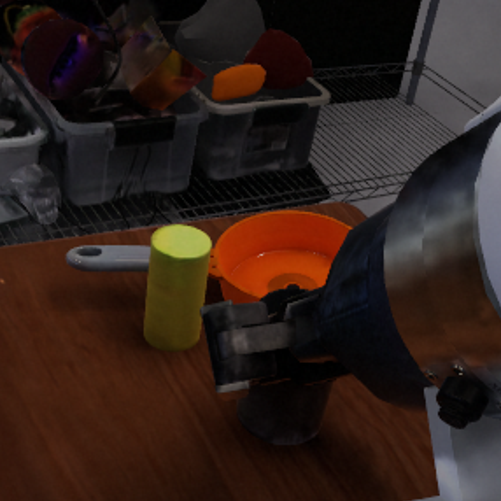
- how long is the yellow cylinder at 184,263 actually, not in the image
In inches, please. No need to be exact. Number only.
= 3
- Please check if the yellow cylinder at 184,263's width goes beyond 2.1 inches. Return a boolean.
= false
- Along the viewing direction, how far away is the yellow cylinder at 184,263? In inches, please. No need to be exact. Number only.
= 17
